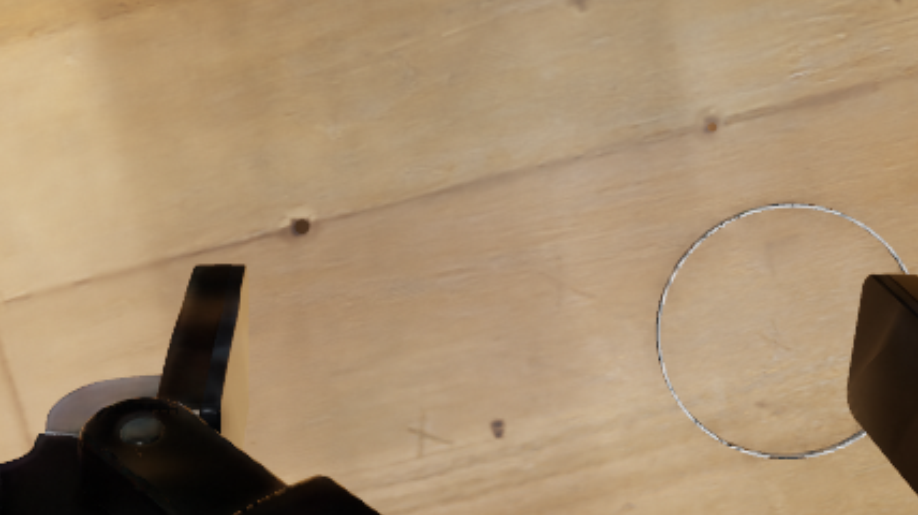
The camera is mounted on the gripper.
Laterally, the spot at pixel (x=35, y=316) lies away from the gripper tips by 12 cm to the left.
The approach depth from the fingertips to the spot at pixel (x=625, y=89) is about 17 cm.
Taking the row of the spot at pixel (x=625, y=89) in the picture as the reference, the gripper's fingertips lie below it.
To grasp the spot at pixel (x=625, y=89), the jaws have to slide right.
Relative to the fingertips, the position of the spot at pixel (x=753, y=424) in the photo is lower.
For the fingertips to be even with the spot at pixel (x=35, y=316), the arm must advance 17 cm.
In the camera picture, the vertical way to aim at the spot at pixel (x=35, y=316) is down.
